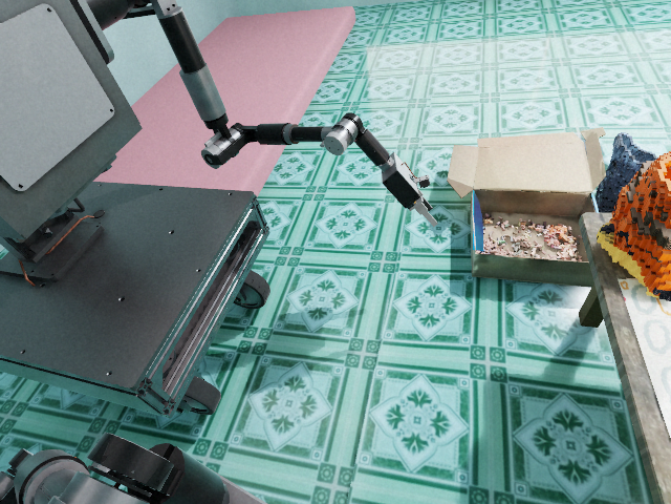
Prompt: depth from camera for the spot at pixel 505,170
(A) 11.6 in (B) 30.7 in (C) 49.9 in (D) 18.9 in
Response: (C) 49.9 in

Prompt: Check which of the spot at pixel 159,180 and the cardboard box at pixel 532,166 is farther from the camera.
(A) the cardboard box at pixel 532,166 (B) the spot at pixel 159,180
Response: (B) the spot at pixel 159,180

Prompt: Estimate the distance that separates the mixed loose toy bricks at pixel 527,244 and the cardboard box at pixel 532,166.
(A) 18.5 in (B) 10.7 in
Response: (B) 10.7 in

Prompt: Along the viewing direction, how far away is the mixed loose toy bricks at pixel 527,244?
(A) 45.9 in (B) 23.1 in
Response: (A) 45.9 in

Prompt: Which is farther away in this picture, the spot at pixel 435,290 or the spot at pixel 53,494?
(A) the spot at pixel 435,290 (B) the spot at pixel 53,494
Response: (A) the spot at pixel 435,290

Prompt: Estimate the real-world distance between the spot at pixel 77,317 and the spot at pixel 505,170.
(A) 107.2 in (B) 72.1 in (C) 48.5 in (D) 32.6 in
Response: (C) 48.5 in

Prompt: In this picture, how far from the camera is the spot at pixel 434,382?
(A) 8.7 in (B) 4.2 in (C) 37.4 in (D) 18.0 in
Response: (C) 37.4 in

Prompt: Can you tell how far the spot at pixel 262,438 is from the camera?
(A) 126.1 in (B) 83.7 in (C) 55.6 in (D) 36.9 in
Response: (D) 36.9 in

